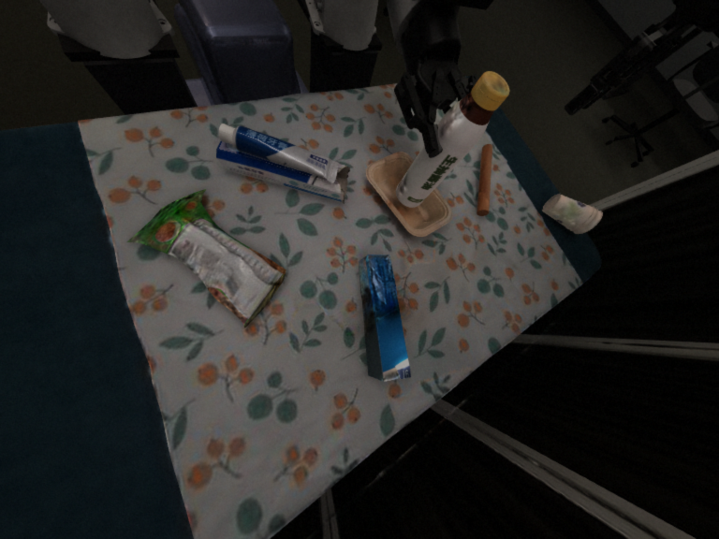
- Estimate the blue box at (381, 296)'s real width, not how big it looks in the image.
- 66 millimeters
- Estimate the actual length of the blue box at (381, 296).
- 202 millimeters
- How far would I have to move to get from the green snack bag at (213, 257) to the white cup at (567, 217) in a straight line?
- 804 millimeters
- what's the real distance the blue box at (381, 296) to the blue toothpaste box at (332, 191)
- 214 millimeters
